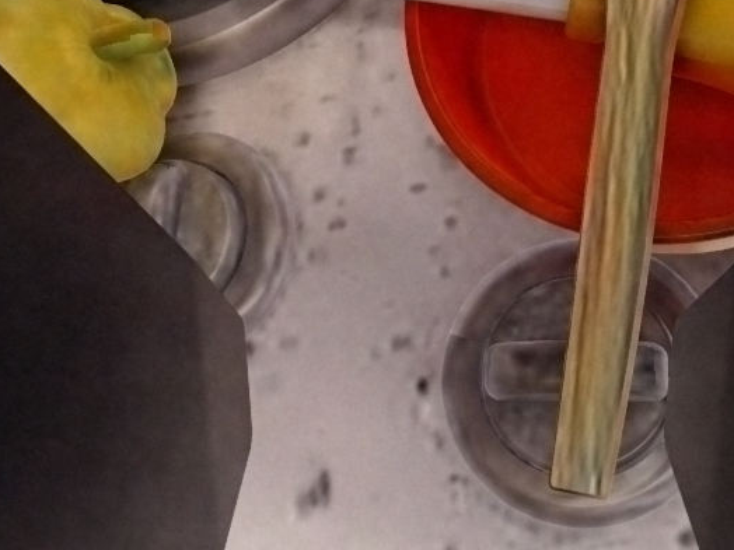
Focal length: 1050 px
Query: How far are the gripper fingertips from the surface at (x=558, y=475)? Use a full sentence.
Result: The surface at (x=558, y=475) is located 7.1 cm from the end effector's fingertips.
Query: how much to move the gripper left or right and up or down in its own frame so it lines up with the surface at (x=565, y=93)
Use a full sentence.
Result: The sideways and vertical offset from the gripper's axis to the surface at (x=565, y=93) is 2.3 cm to the right and 1.4 cm down.
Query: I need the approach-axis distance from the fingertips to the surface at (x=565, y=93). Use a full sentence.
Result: To be level with the surface at (x=565, y=93), the gripper must still advance 11.7 cm.
